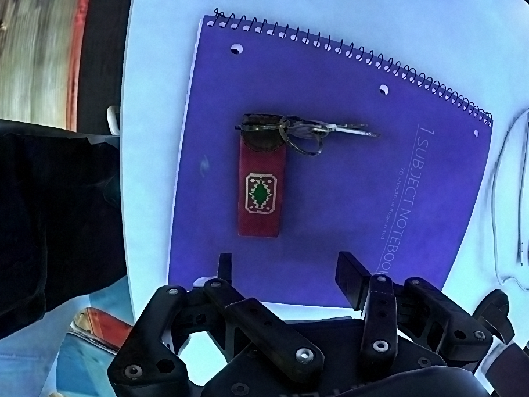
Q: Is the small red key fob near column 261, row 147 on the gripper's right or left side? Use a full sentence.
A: Horizontally, the small red key fob near column 261, row 147 is offset from the gripper to the left.
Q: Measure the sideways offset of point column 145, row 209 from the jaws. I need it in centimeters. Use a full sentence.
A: Seen from the wrist camera, point column 145, row 209 is offset from the fingertips by 10.0 cm to the left.
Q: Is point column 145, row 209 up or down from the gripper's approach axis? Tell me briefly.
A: It's up.
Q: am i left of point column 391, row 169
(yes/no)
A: Yes.
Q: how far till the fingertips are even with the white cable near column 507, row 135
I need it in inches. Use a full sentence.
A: Along the tool axis, the white cable near column 507, row 135 sits beyond the tool tip by 1.1 in.
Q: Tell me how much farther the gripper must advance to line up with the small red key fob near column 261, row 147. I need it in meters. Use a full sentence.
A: The gripper's remaining advance to be level with the small red key fob near column 261, row 147 is 0.010 m.
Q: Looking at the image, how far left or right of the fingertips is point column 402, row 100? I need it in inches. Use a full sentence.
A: To line the gripper up with point column 402, row 100, it needs to move 3.7 in to the right.
